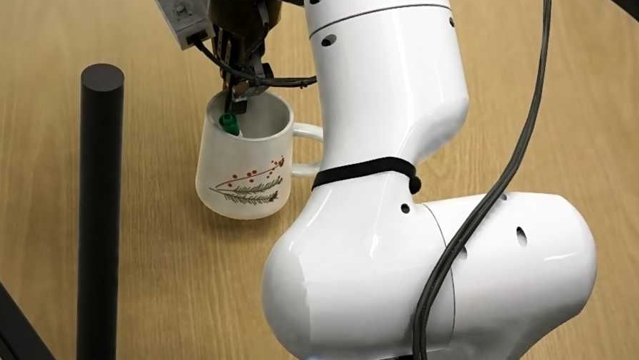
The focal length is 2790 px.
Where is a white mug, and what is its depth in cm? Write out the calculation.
Pixel: (223, 166)
Edges: (250, 220), (270, 91)
Apparent span = √((270 - 250)² + (220 - 91)²) = 131 px
Real span ≈ 13.3 cm
Depth = focal length · real span / apparent span = 2790 · 13.3 / 131 = 283.3 cm
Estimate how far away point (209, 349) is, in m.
2.75
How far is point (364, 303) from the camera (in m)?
2.01
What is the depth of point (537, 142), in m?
3.01
